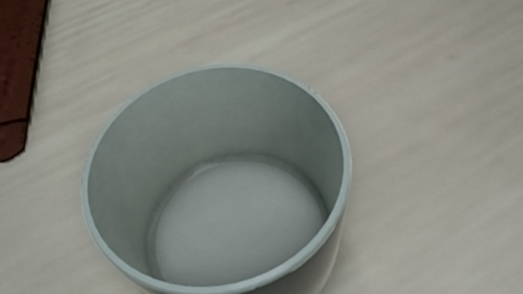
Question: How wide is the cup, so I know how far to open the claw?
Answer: The cup has a width of 64 mm.

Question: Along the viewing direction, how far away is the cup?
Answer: From the lens, the cup is about 125 mm away.

